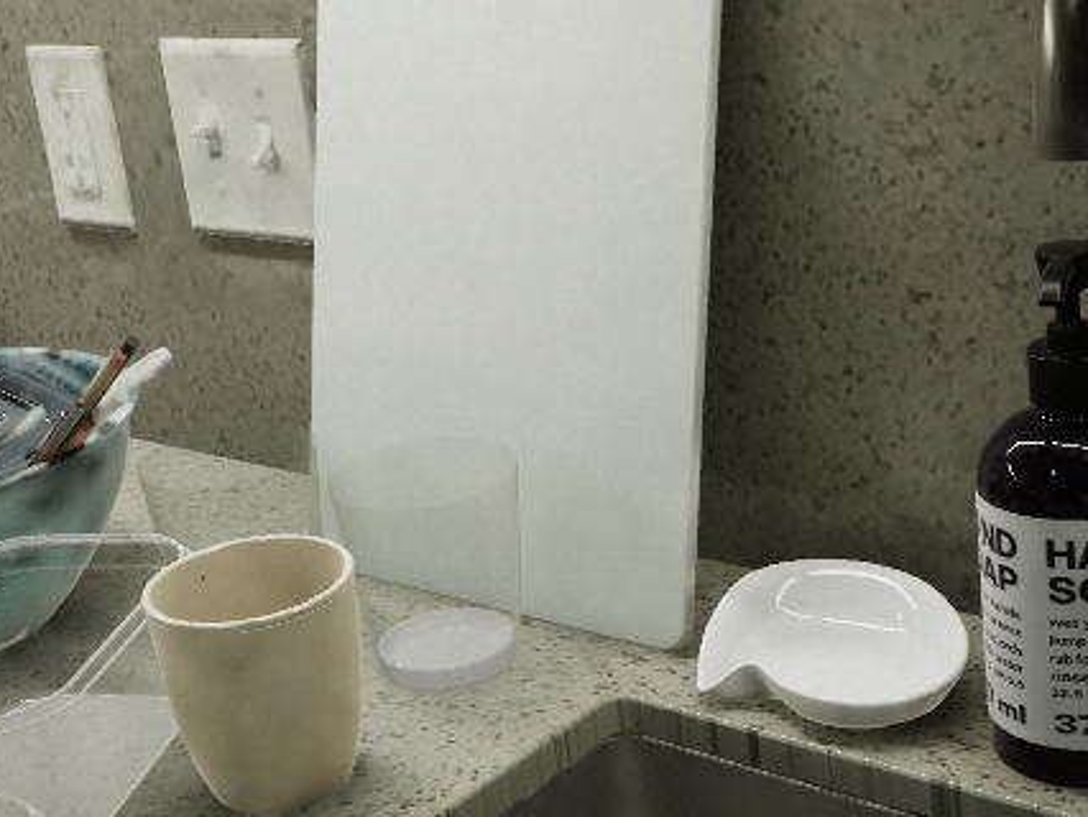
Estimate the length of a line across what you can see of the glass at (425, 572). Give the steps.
Physical span: about 12.5 cm
Opposite edges: (421, 439), (429, 691)
Span in pixels = sqrt((429 - 421)^2 + (691 - 439)^2) = 252 px
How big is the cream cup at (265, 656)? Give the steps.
Physical span: about 12.2 cm
Opposite edges: (237, 541), (303, 809)
Span in pixels = sqrt((303 - 237)^2 + (809 - 541)^2) = 276 px
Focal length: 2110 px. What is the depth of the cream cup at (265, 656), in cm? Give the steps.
Depth = focal length * physical span / span in pixels = 2110 * 12.2 / 276 = 93.3 cm
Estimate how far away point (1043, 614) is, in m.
0.804
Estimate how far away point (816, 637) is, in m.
0.971
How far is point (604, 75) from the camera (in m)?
0.975
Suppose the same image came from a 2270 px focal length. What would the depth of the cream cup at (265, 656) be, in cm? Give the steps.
Depth = focal length * physical span / span in pixels = 2270 * 12.2 / 276 = 100.3 cm
